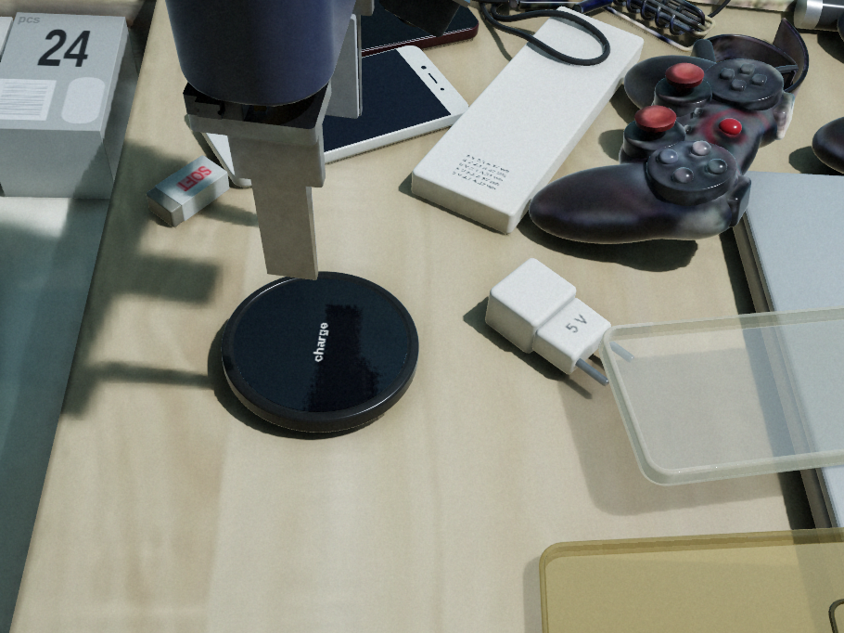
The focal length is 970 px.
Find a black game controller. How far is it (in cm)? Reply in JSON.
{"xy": [674, 193], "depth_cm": 46.5}
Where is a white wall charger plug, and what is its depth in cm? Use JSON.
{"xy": [530, 325], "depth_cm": 44.6}
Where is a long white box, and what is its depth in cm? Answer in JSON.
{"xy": [455, 177], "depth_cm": 50.7}
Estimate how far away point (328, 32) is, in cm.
27.0
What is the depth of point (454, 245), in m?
0.500
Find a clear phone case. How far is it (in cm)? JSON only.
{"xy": [727, 380], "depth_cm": 43.4}
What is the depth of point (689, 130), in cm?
49.7
